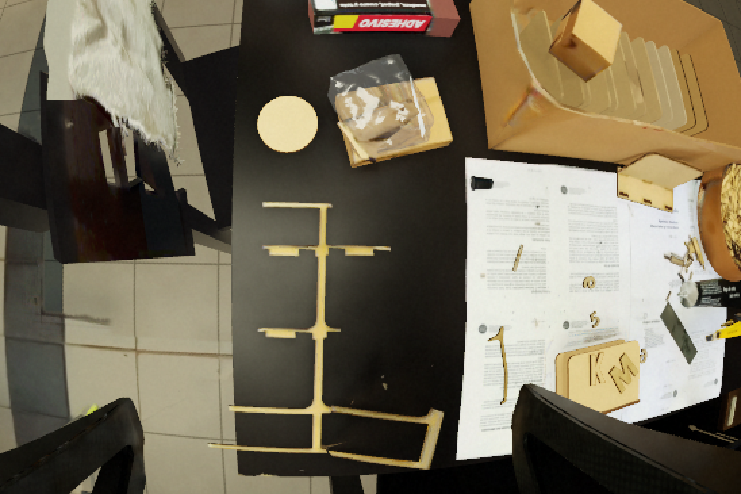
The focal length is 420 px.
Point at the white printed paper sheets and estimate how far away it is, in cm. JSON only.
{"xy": [530, 206], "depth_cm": 38.5}
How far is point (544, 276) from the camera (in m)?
0.38
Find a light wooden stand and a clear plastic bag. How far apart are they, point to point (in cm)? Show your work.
Light wooden stand: at (636, 180), depth ≈ 39.0 cm
Clear plastic bag: at (369, 122), depth ≈ 32.4 cm
Gap in the image plane ≈ 32.5 cm
Depth gap = 39.0 - 32.4 = 6.6 cm
Distance = √(gap in the image plane² + depth gap²) = √(32.5² + 6.6²) = 33.2 cm
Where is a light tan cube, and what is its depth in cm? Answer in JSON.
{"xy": [582, 30], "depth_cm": 28.7}
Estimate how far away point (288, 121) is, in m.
0.38
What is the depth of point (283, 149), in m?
0.38
